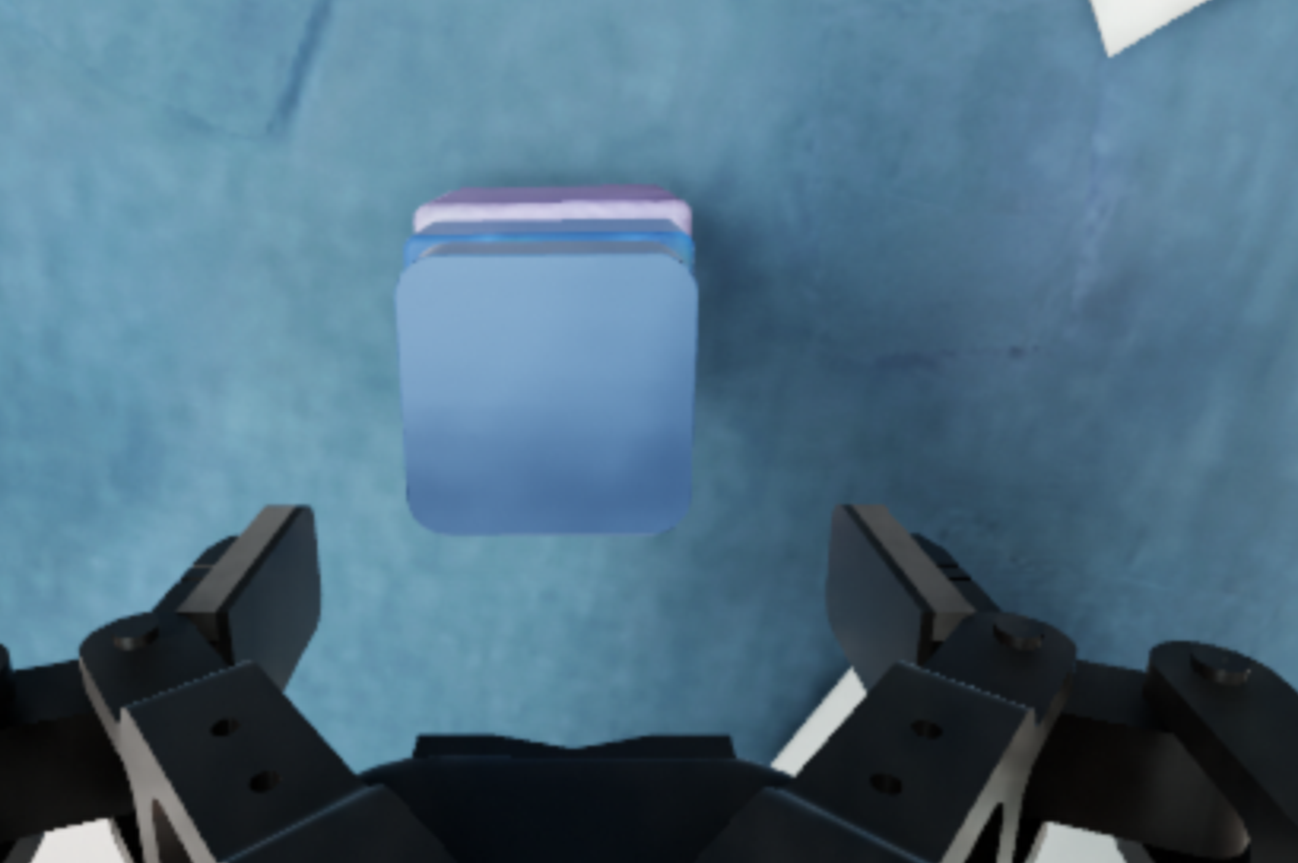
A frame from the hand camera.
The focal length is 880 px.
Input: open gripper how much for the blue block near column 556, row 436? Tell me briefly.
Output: About 5.9 cm, judging by the image.
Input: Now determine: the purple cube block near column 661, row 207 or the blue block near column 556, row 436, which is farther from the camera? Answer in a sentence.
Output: The farther one is the purple cube block.
